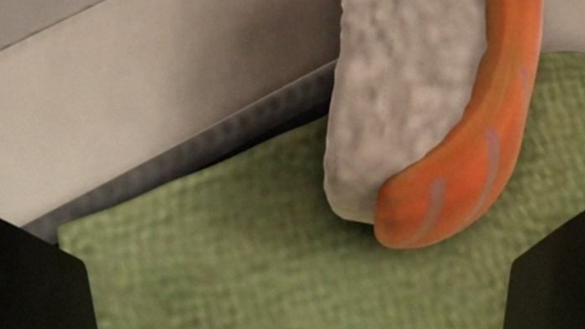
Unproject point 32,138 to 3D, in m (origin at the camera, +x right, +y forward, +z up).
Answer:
(-0.050, 0.146, 0.005)

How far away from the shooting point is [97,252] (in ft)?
0.416

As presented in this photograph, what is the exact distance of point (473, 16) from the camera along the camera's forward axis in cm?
10.7

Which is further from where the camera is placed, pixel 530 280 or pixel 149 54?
pixel 149 54

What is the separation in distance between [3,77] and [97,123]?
0.022m

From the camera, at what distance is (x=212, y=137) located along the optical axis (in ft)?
0.456

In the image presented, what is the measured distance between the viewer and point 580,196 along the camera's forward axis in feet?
0.410

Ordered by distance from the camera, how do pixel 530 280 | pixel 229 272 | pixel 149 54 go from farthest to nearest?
pixel 149 54 > pixel 229 272 > pixel 530 280

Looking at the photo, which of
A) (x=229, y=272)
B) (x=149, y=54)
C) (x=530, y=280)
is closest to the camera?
(x=530, y=280)

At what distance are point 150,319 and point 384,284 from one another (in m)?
0.039

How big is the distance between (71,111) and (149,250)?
0.037 meters

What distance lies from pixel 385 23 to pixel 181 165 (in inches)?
1.93

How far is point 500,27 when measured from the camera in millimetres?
105

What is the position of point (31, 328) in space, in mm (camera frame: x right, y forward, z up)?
(-23, 68, -15)

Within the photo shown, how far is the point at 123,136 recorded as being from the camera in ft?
0.475

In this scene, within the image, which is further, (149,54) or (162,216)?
(149,54)

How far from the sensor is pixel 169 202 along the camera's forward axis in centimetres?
12.9

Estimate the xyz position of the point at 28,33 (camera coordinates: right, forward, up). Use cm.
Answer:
(-5.2, 15.2, 2.6)

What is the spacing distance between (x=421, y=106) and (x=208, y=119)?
0.176ft

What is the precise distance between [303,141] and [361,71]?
0.028m

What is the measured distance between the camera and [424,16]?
0.353 feet

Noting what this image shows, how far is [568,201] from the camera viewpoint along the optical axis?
125 millimetres
